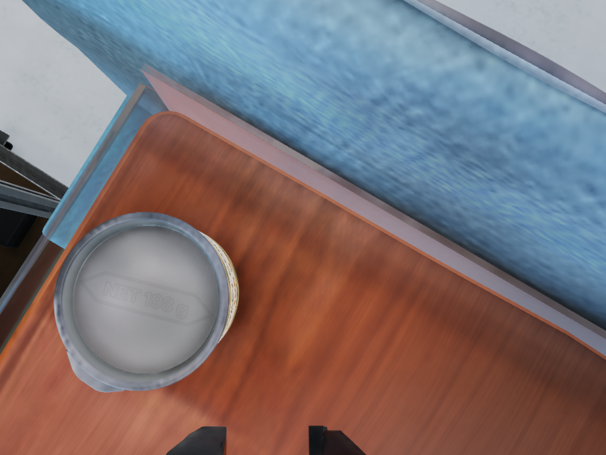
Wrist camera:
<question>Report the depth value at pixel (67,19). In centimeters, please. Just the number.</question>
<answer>26</answer>
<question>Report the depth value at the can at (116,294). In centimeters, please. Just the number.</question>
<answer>20</answer>
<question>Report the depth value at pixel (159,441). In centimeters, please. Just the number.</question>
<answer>24</answer>
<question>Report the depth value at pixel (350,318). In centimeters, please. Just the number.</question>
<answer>25</answer>
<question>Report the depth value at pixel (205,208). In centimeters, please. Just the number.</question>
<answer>25</answer>
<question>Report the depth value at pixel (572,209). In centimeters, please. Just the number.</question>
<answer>15</answer>
